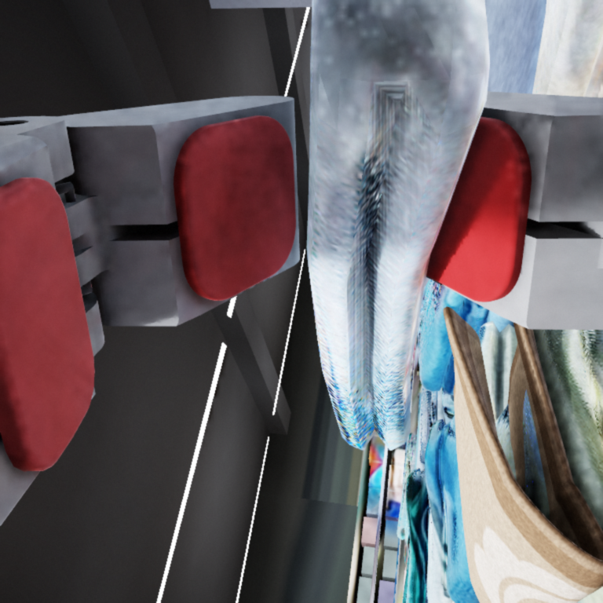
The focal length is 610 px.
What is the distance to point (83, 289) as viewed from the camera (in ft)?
0.329

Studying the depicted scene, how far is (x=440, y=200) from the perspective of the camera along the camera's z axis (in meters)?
0.091

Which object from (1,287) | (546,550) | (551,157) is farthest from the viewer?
(546,550)

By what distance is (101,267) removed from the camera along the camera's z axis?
10.2 cm

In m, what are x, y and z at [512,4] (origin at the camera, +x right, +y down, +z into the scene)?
(0.066, -0.093, 0.191)

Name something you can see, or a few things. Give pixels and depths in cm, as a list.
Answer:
- tan towel (557, 573): 24.4 cm

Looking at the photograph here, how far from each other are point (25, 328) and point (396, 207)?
0.057m

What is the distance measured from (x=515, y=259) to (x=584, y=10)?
0.221 metres

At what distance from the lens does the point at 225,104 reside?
0.385 feet

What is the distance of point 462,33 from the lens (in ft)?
0.236

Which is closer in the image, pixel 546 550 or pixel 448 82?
pixel 448 82

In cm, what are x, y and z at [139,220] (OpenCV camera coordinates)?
(-2.6, -1.3, 10.0)

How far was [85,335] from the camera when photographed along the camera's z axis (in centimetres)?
8.0

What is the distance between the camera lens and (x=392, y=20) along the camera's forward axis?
7.2 centimetres

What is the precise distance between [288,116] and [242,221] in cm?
2.5

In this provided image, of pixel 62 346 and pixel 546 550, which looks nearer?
pixel 62 346

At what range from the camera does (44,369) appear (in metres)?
0.068

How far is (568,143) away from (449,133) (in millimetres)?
23
